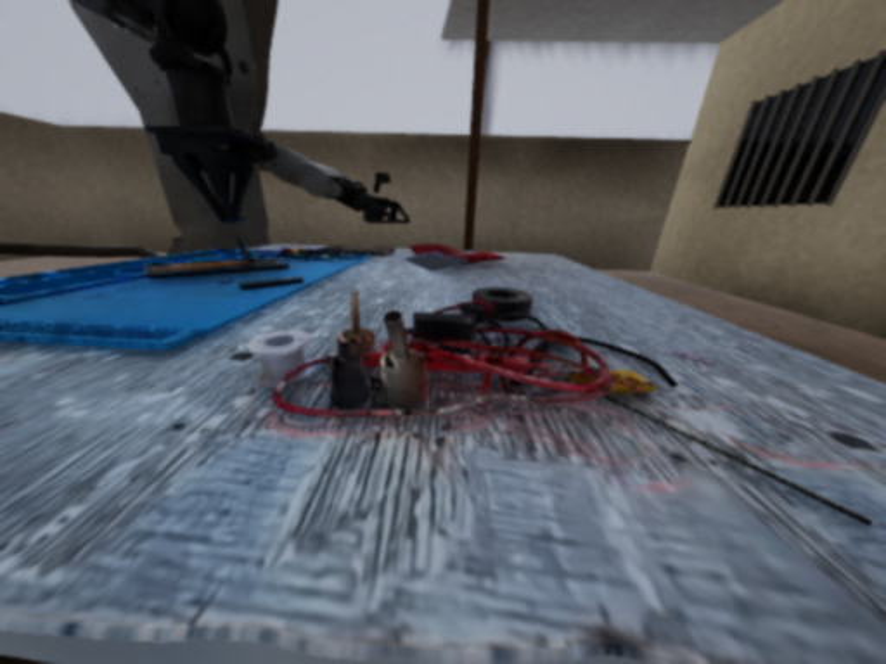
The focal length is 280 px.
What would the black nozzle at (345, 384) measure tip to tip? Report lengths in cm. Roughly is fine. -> ~3 cm
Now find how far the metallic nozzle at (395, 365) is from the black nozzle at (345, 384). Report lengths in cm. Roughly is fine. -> ~3 cm
